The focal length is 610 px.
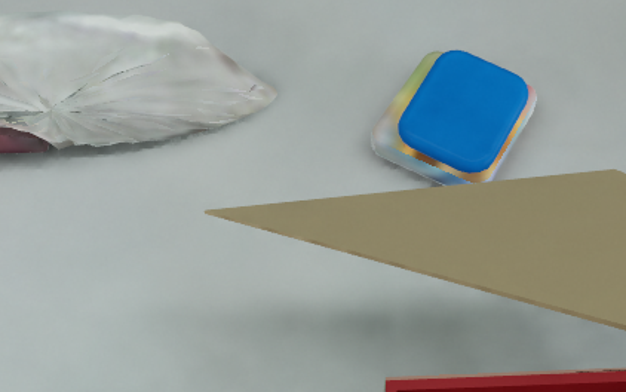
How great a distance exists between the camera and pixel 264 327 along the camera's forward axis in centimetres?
46.0

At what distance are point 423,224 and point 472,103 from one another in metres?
0.245

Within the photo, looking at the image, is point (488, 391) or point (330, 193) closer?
point (488, 391)

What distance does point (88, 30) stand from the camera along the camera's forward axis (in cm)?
51.0

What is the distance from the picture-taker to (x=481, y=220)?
0.277 metres

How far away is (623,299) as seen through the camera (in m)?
0.204

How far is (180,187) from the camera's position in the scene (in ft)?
1.767

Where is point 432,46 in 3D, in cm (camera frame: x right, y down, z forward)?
(11.7, -14.6, 60.0)

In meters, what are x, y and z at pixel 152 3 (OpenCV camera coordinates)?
(-0.171, -0.204, 0.673)

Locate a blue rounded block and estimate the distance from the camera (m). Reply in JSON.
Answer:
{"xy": [478, 112], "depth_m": 0.491}

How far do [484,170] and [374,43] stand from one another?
198 millimetres

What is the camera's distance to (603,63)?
567mm

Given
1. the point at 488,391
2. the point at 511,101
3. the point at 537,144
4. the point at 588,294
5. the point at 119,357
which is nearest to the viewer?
the point at 488,391

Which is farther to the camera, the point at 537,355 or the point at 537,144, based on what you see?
the point at 537,144

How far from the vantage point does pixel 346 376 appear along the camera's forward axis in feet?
1.420

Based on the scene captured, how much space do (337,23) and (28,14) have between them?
0.281 meters

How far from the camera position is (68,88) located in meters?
0.506

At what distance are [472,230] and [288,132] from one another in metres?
0.314
